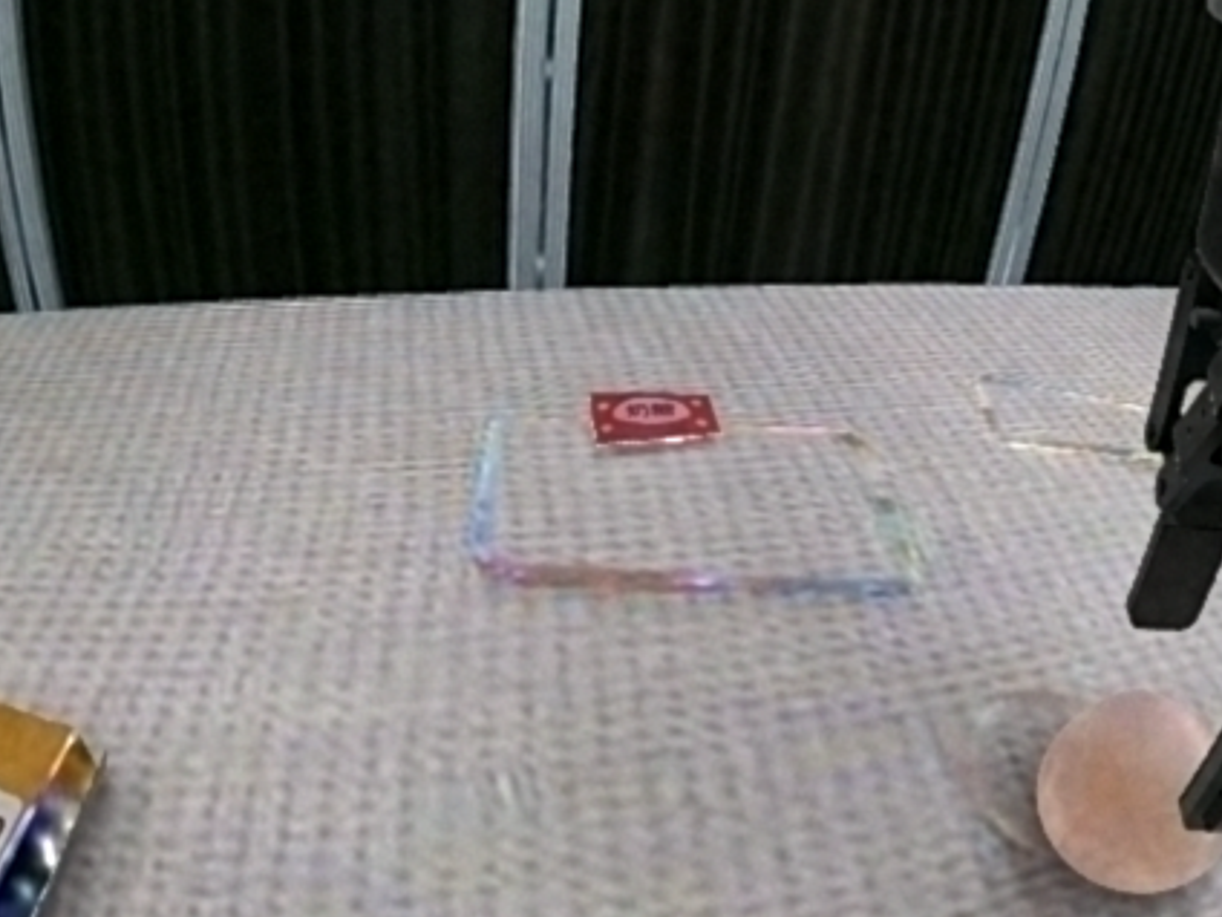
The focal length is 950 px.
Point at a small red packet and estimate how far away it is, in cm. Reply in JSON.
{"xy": [612, 422], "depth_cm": 40.6}
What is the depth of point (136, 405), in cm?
39.1
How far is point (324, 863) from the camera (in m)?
0.222
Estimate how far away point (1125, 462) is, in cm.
42.7
